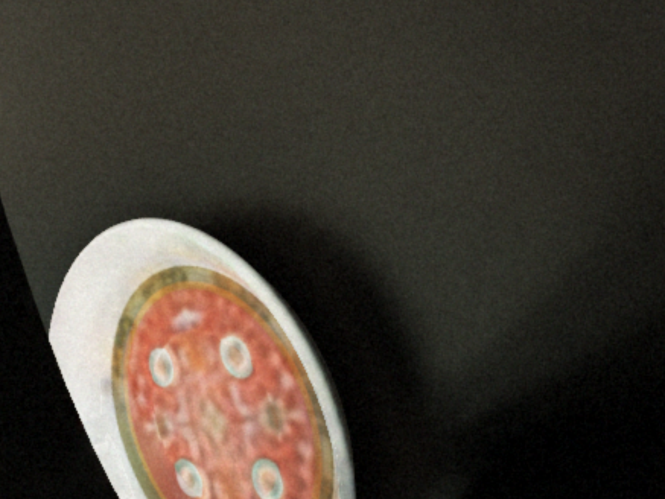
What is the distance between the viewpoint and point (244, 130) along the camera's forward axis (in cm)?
13.8

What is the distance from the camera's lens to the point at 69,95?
17.2 centimetres

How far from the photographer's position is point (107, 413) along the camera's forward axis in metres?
0.171

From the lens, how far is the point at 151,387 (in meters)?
0.162

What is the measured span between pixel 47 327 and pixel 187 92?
0.283 feet

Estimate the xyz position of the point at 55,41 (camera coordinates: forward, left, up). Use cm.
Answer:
(17.2, 6.7, 5.0)

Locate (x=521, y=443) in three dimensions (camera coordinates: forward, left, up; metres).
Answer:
(0.112, -0.029, -0.030)

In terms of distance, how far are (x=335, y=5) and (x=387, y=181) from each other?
0.031 metres

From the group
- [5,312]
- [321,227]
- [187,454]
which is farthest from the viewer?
[187,454]

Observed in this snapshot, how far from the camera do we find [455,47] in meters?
0.107

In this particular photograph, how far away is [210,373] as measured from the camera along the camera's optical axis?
14.9cm

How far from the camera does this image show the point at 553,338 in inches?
4.17

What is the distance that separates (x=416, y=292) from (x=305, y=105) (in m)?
0.039

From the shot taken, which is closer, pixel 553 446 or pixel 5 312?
pixel 5 312

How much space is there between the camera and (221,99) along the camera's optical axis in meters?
0.140

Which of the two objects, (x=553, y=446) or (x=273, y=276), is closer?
(x=553, y=446)

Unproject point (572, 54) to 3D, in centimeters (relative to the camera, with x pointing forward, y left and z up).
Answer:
(9.6, -3.3, 2.7)

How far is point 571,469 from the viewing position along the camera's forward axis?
108 mm

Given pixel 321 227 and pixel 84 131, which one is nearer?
pixel 321 227

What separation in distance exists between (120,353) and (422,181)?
89mm

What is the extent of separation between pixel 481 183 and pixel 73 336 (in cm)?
10.3

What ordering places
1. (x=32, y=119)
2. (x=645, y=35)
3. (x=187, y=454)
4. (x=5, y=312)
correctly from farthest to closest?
(x=32, y=119)
(x=187, y=454)
(x=645, y=35)
(x=5, y=312)

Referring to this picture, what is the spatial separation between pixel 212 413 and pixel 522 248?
77mm
